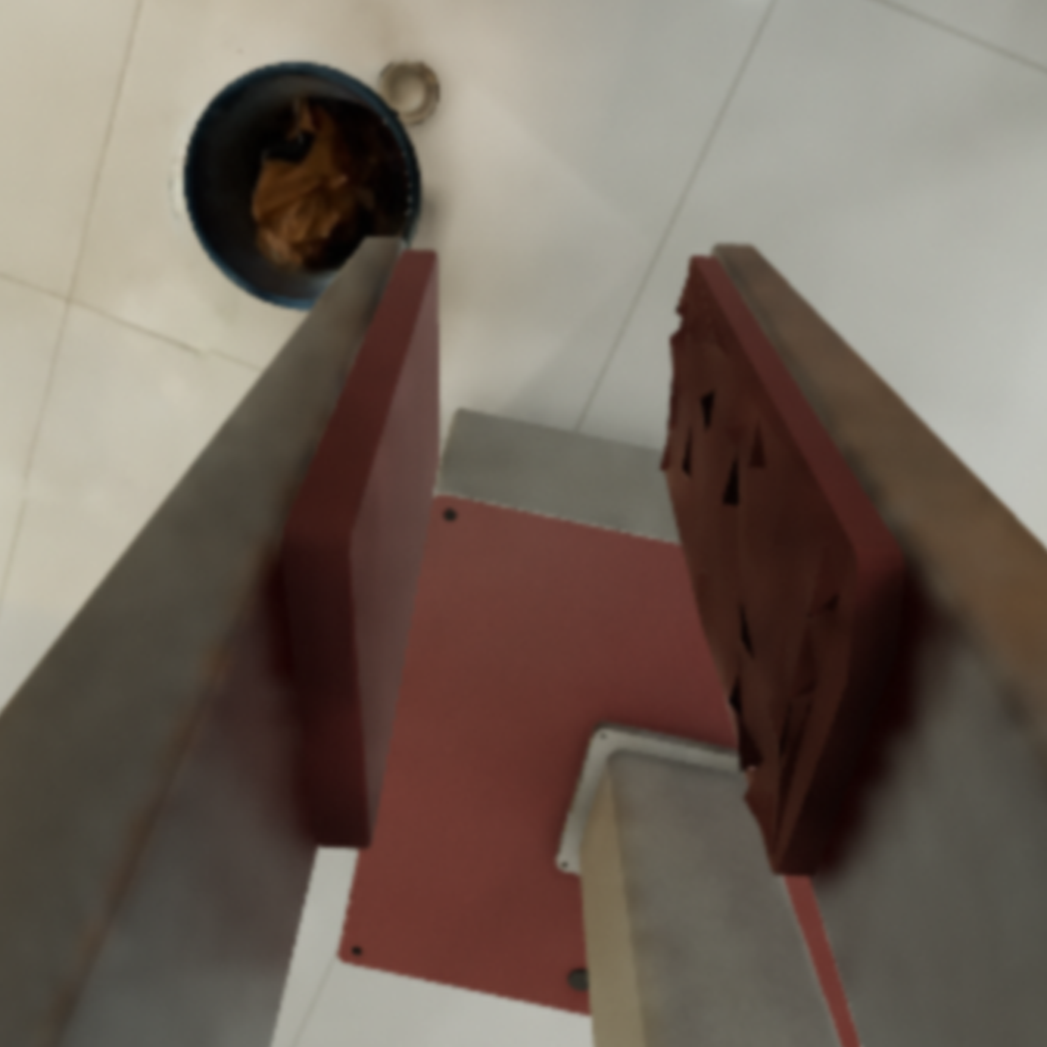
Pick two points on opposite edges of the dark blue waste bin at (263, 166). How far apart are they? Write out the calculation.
True size ≈ 21.9 cm
Opposite edges: (199, 240), (398, 116)
Size in pixels = √((398 - 199)² + (240 - 116)²) = 234 px
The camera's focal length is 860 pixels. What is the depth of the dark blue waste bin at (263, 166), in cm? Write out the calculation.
Distance = focal length × true size / size in pixels = 860 × 21.9 / 234 = 80.5 cm
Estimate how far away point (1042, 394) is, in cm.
101.8
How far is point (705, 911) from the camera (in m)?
0.665
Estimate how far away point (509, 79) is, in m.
0.956
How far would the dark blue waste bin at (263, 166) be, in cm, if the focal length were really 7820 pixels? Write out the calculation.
Distance = focal length × true size / size in pixels = 7820 × 21.9 / 234 = 731.9 cm
